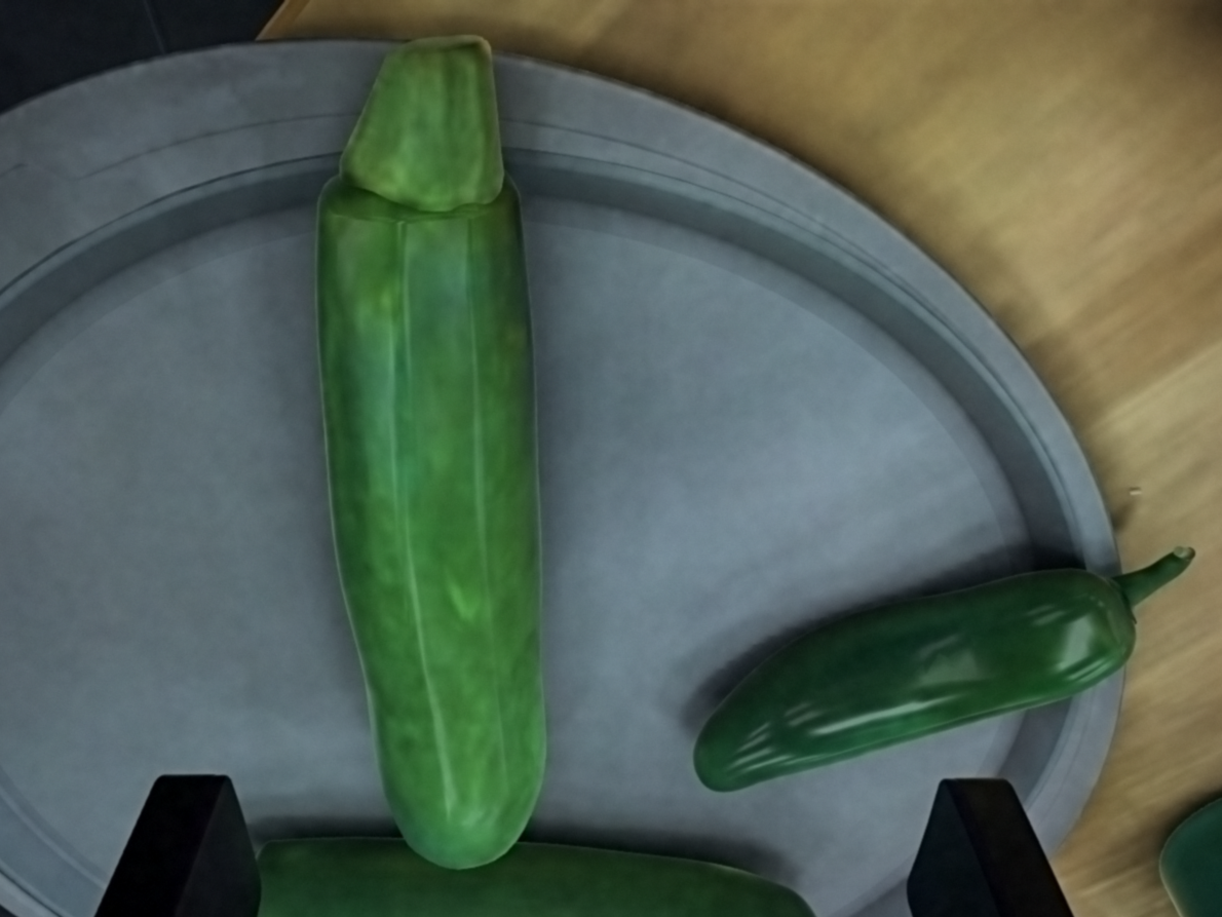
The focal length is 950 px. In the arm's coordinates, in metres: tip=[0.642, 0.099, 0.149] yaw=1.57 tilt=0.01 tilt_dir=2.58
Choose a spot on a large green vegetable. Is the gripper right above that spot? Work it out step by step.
Large green vegetable: pixel (426, 224)
Going straight down, the gripper lands at: (578, 366)
Error right in the picture ~ -0.022 m
Error up in the picture ~ 0.043 m
Picture right, in the arm's axes = (cos(yaw), sin(yaw)) = (cos(1.57), sin(1.57)) = (0.001, 1.000)
Picture up, in the arm's axes = (-sin(yaw), cos(yaw)) = (-1.000, 0.001)
Move = error right * picture right + error up * picture up = -0.022 * (0.001, 1.000) + 0.043 * (-1.000, 0.001) = (-0.043, -0.022) m
Target = tip + move = (0.642, 0.099) + (-0.043, -0.022) = (0.599, 0.077) m
Length of the move = sqrt((-0.043)**2 + (-0.022)**2) = 0.048 m
Lined up (within 0.02 m)? 0.048 >= 0.02, so no
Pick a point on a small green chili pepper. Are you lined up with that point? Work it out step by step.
Small green chili pepper: pixel (793, 697)
Going straight down, the gripper lands at: (578, 366)
Error right in the picture ~ 0.051 m
Error up in the picture ~ -0.079 m
Picture right, in the arm's axes = (cos(yaw), sin(yaw)) = (cos(1.57), sin(1.57)) = (0.001, 1.000)
Picture up, in the arm's axes = (-sin(yaw), cos(yaw)) = (-1.000, 0.001)
Move = error right * picture right + error up * picture up = 0.051 * (0.001, 1.000) + (-0.079) * (-1.000, 0.001) = (0.079, 0.051) m
Target = tip + move = (0.642, 0.099) + (0.079, 0.051) = (0.721, 0.150) m
Length of the move = sqrt(0.079**2 + 0.051**2) = 0.094 m
Lined up (within 0.02 m)? 0.094 >= 0.02, so no
